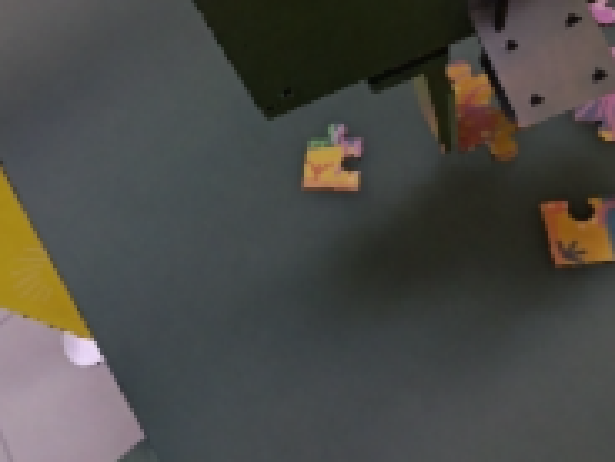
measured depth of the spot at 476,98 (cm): 28.6
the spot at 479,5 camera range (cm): 18.0
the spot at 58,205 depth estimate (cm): 39.5
